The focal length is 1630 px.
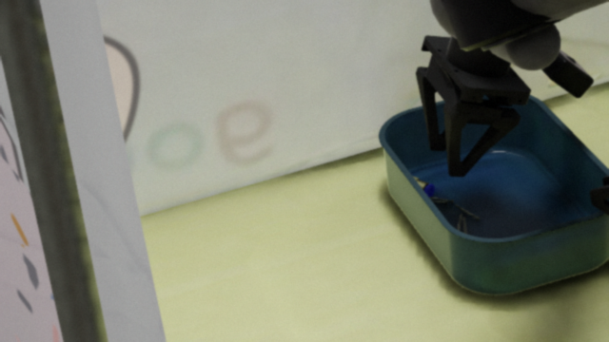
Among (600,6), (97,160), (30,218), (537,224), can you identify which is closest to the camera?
(97,160)

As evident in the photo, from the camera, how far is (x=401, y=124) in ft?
5.161

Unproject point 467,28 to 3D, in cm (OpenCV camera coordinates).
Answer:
(10.2, -8.9, 101.8)

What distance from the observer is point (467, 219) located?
4.987 ft

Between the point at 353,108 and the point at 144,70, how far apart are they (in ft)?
0.714

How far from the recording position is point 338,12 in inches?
60.07

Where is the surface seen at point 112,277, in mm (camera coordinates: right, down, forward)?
(-116, 65, 992)

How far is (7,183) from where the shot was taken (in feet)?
3.628

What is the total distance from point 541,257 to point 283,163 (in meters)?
0.313

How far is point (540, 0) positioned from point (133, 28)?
57.1 centimetres

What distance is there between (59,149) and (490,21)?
1.143 ft

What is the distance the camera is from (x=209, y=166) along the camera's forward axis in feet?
5.195

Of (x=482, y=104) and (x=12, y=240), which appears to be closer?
(x=12, y=240)

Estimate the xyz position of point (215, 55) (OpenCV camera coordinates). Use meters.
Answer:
(-0.083, -0.107, 1.515)

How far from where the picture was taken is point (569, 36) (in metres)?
1.639

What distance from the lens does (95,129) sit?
913 millimetres

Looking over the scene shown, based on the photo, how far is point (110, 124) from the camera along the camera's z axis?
0.859 metres

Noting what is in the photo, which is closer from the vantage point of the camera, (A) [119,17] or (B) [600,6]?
(A) [119,17]

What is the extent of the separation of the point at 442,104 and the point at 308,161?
5.66 inches

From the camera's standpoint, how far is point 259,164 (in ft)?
5.250

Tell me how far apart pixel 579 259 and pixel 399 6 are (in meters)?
0.303

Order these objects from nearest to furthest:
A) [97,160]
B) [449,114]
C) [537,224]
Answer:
[97,160], [449,114], [537,224]

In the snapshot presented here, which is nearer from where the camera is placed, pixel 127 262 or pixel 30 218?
pixel 127 262
